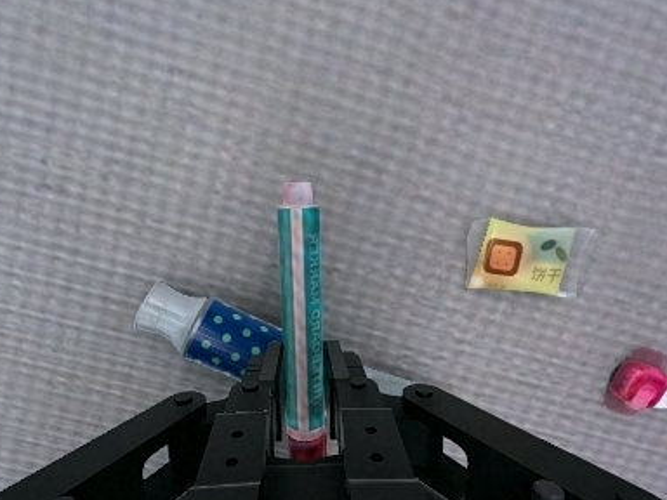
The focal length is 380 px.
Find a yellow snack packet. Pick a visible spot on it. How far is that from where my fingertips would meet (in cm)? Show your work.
Where the fingertips would meet: at (304, 371), depth ≈ 15.1 cm
Yellow snack packet: at (558, 247), depth ≈ 21.7 cm
Ahead = object depth - fingertip depth = 21.7 - 15.1 = 6.6 cm
Right of the fingertips ≈ 14.5 cm
Down from the fingertips ≈ -5.5 cm
Distance = √(ahead² + right² + down²) = √(6.6² + 14.5² + (-5.5)²) = 16.9 cm
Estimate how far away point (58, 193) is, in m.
0.219
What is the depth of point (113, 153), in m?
0.214
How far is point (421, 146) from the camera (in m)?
0.214
